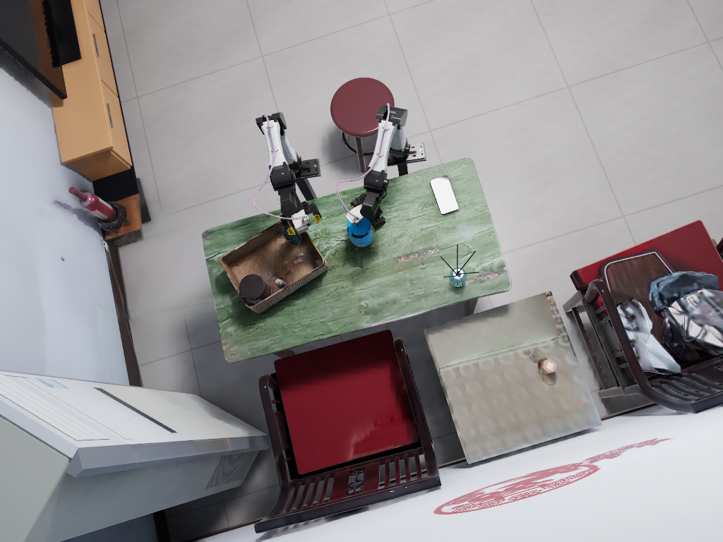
distance camera the stool at [358, 101] Answer: 309 cm
distance camera the surface at [92, 527] Answer: 177 cm
distance camera the side table at [506, 363] Answer: 256 cm
distance camera the red armchair seat at [355, 415] Answer: 270 cm
distance camera the surface at [289, 486] Answer: 250 cm
distance camera the surface at [616, 376] Answer: 274 cm
Based on this photo, what's the distance between the stool at [358, 101] and the red armchair seat at [355, 415]? Answer: 152 cm
How much deeper does the surface at [558, 190] sit in the image than the surface at [139, 436]? Answer: 145 cm
